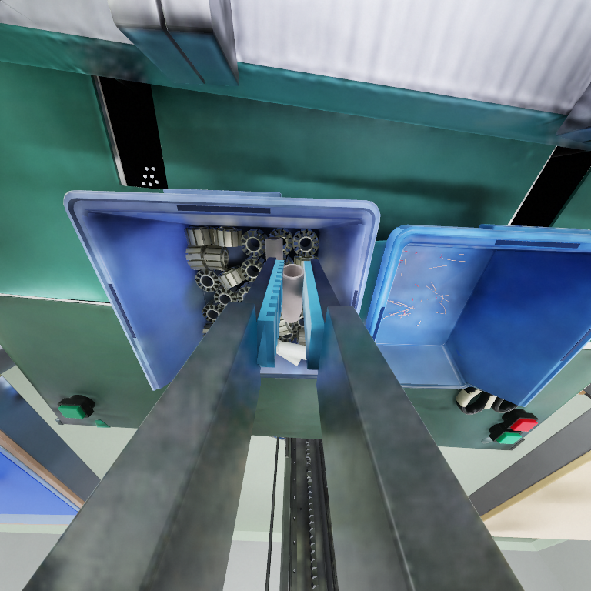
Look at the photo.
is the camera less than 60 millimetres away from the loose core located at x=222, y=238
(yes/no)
No
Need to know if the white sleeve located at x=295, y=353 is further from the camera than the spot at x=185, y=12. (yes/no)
Yes
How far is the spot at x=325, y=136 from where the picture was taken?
It's about 11 centimetres away.
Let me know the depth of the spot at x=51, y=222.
It's about 13 centimetres away.
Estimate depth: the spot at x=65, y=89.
Roughly 10 centimetres.
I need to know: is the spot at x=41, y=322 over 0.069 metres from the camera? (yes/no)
Yes
